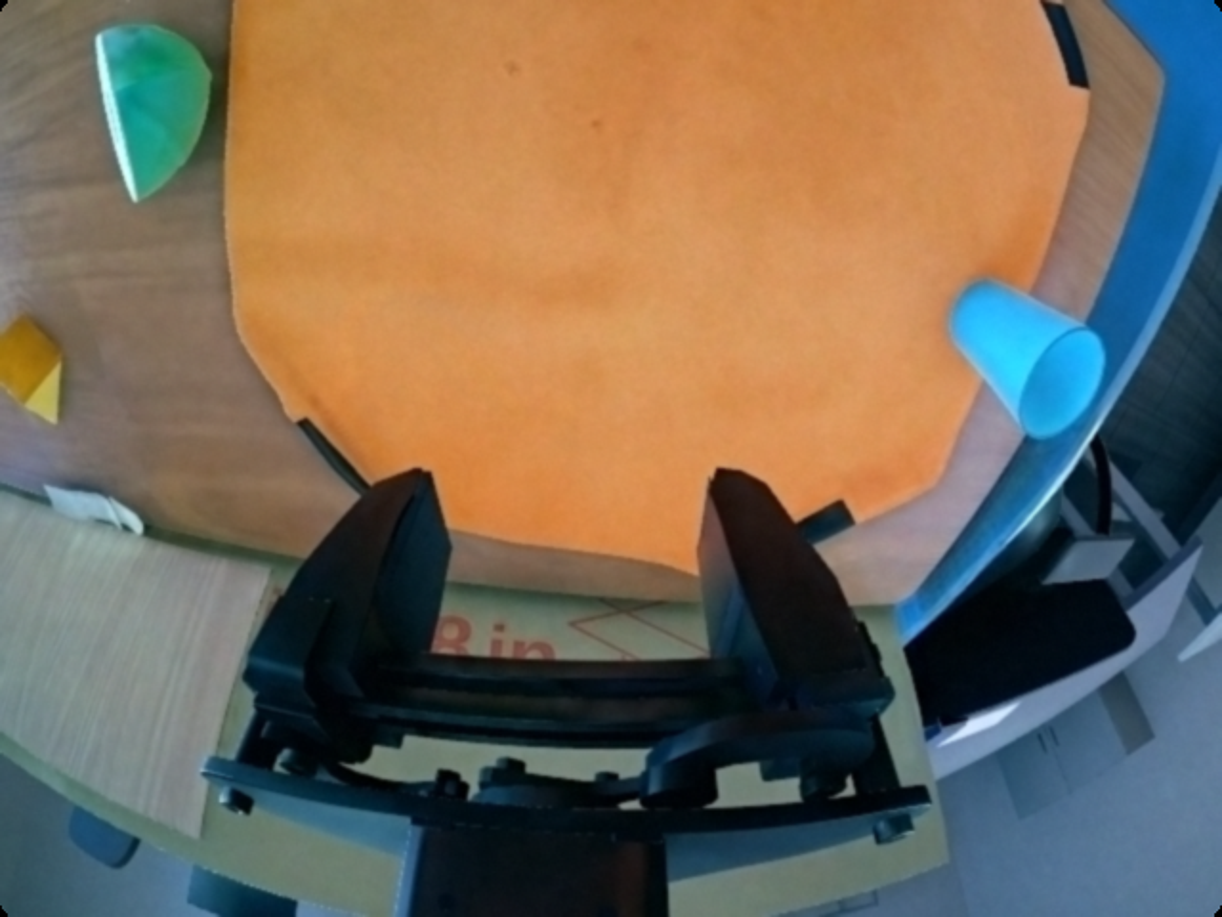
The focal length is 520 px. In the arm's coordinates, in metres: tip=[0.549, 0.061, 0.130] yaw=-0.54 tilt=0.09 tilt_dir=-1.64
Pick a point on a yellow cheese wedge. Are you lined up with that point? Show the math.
Yellow cheese wedge: pixel (27, 377)
Where the gripper would land: (575, 338)
Offset right in the image: about -0.260 m
Offset up in the image: about 0.021 m (measured in the arm's xy plane; from this camera angle, the point appears below the landing spot)
Image right, in the arm's axes = (cos(yaw), sin(yaw)) = (cos(-0.54), sin(-0.54)) = (0.858, -0.514)
Image up, in the arm's axes = (-sin(yaw), cos(yaw)) = (0.514, 0.858)
Move = offset right * image right + offset up * image up = -0.260 * (0.858, -0.514) + 0.021 * (0.514, 0.858) = (-0.212, 0.152) m
Goal = tip + move = (0.549, 0.061) + (-0.212, 0.152) = (0.337, 0.213) m
Length of the move = sqrt((-0.212)^2 + 0.152^2) = 0.261 m
Lined up (within 0.02 m)? 0.261 >= 0.02, so no
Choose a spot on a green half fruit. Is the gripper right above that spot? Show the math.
Green half fruit: pixel (142, 117)
Where the gripper would land: (575, 338)
Offset right in the image: about -0.108 m
Offset up in the image: about 0.095 m
Image right, in the arm's axes = (cos(yaw), sin(yaw)) = (cos(-0.54), sin(-0.54)) = (0.858, -0.514)
Image up, in the arm's axes = (-sin(yaw), cos(yaw)) = (0.514, 0.858)
Move = offset right * image right + offset up * image up = -0.108 * (0.858, -0.514) + 0.095 * (0.514, 0.858) = (-0.044, 0.137) m
Goal = tip + move = (0.549, 0.061) + (-0.044, 0.137) = (0.505, 0.198) m
Length of the move = sqrt((-0.044)^2 + 0.137^2) = 0.144 m
Lined up (within 0.02 m)? 0.144 >= 0.02, so no
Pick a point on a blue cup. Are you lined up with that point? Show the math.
Blue cup: pixel (1037, 348)
Where the gripper would land: (575, 338)
Offset right in the image: about 0.137 m
Offset up in the image: about 0.026 m
Image right, in the arm's axes = (cos(yaw), sin(yaw)) = (cos(-0.54), sin(-0.54)) = (0.858, -0.514)
Image up, in the arm's axes = (-sin(yaw), cos(yaw)) = (0.514, 0.858)
Move = offset right * image right + offset up * image up = 0.137 * (0.858, -0.514) + 0.026 * (0.514, 0.858) = (0.131, -0.048) m
Goal = tip + move = (0.549, 0.061) + (0.131, -0.048) = (0.680, 0.013) m
Length of the move = sqrt(0.131^2 + (-0.048)^2) = 0.140 m
Lined up (within 0.02 m)? 0.140 >= 0.02, so no
